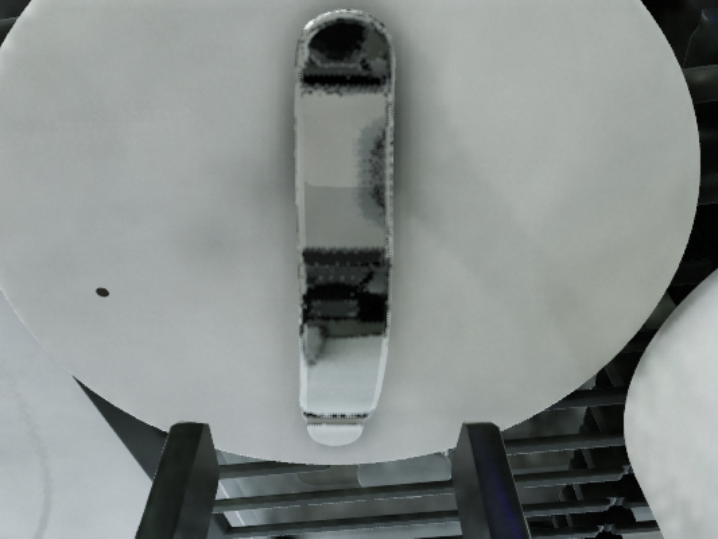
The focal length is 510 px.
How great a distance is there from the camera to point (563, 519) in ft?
1.16

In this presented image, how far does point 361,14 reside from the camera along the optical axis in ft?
0.33

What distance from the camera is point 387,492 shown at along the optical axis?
0.28 metres

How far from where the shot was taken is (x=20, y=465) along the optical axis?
0.33 m

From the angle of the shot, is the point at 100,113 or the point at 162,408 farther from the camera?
the point at 162,408

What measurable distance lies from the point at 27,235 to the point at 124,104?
0.05 m

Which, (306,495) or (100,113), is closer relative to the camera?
(100,113)

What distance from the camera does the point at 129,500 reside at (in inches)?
14.41

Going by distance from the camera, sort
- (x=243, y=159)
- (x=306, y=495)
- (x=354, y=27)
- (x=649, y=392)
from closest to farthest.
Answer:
(x=354, y=27) < (x=243, y=159) < (x=649, y=392) < (x=306, y=495)

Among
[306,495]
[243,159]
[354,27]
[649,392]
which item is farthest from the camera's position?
[306,495]

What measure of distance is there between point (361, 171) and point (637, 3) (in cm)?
6.5

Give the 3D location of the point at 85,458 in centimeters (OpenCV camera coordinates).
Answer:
(-17.9, 12.4, 32.8)

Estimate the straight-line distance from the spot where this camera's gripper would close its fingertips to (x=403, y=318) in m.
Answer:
0.05

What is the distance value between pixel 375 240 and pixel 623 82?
65 mm

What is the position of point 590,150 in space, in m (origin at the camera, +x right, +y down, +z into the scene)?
(0.056, -0.029, 0.127)

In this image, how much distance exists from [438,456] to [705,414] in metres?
0.18

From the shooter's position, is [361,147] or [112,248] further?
[112,248]

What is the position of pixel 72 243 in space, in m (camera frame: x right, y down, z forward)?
(-0.079, -0.007, 0.137)

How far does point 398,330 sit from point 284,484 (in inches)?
10.48

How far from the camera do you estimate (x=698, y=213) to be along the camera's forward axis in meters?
0.20

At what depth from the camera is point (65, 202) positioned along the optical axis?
0.13 metres

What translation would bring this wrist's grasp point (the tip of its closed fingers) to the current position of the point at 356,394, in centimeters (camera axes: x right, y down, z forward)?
(0.4, -0.2, 2.3)

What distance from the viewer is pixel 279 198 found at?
13.1 cm

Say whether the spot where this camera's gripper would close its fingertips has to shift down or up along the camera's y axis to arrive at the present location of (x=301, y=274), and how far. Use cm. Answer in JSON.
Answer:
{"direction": "up", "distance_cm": 3.5}

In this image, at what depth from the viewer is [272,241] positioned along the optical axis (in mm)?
140

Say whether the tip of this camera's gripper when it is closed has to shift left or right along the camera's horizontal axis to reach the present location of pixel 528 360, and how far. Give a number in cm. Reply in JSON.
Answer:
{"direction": "right", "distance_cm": 6.3}

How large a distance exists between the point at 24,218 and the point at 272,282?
6.8 cm
